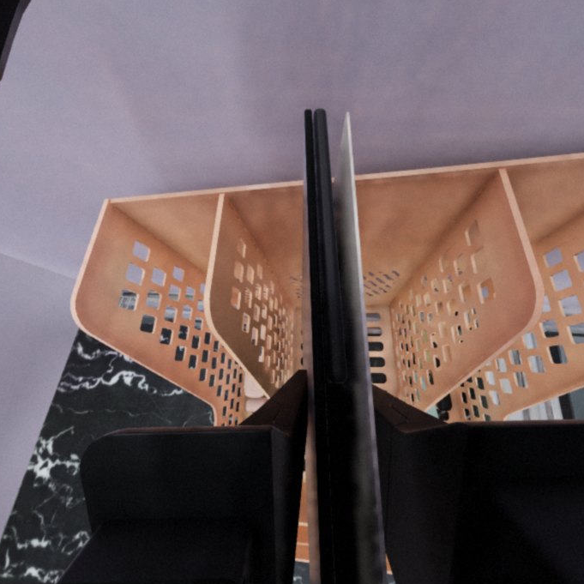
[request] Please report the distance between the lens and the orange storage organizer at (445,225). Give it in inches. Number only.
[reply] 6.5
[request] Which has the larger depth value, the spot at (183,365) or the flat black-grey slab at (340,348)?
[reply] spot at (183,365)
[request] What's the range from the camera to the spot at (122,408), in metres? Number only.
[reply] 0.396
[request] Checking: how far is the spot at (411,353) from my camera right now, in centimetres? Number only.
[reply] 26.4
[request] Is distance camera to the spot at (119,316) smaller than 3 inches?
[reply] nope
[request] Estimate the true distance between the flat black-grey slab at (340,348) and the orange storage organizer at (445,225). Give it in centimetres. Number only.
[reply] 16.4
